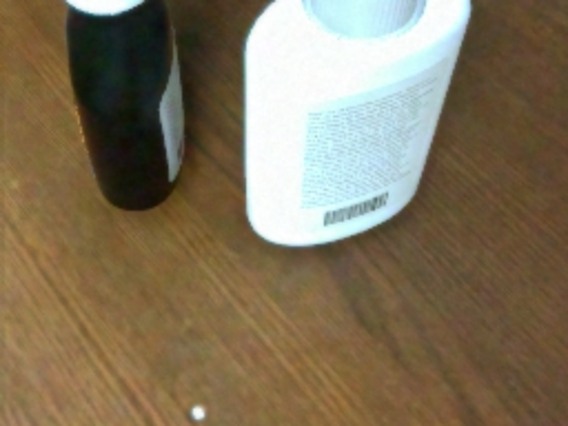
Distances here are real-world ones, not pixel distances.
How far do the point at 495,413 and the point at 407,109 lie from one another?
9.6 centimetres

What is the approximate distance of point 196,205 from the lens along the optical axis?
0.310m

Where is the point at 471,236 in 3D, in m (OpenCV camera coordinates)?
(0.062, 0.007, 0.308)

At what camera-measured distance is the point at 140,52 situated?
0.811 ft

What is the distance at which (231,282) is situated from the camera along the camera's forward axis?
11.59 inches

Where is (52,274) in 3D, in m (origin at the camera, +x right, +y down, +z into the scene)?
(-0.080, 0.021, 0.293)

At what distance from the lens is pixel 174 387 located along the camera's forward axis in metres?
0.275

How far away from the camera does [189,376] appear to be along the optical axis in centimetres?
27.7

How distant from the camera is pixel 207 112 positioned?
33.2cm

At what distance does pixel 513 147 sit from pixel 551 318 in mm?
66

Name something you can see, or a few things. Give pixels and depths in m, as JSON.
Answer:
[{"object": "dark bottle", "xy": [103, 52], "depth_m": 0.245}, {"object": "white bottle", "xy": [349, 138], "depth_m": 0.251}]

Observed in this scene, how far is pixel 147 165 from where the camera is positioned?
27.9 cm

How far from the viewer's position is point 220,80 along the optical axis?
340 millimetres
